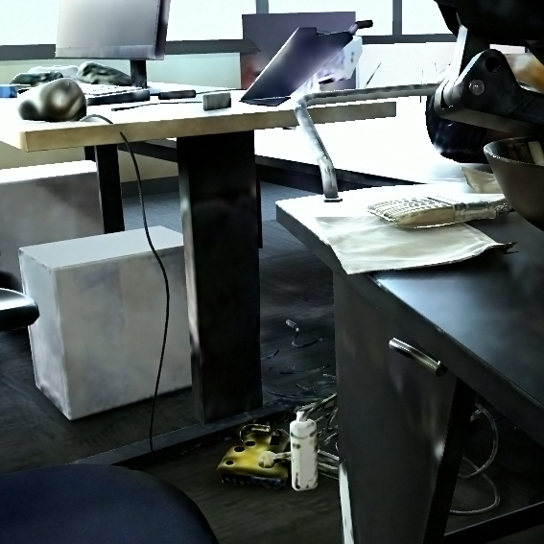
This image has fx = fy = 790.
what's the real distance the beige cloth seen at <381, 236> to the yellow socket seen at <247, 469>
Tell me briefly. That's roughly 3.7 feet.
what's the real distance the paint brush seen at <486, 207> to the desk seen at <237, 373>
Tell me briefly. That's roughly 4.2 feet.
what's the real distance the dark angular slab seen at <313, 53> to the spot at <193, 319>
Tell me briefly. That's roughly 2.0 feet.
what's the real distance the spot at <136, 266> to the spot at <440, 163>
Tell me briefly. That's roughly 2.5 feet.
